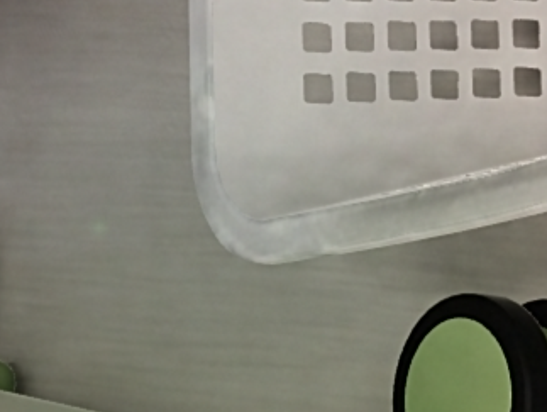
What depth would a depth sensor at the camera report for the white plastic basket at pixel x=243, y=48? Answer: 1.092 meters
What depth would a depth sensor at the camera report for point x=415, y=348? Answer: 1.087 meters
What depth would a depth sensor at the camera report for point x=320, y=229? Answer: 1.036 meters
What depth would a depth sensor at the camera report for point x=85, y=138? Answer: 1.360 meters
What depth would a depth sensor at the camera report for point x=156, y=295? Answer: 1.314 meters
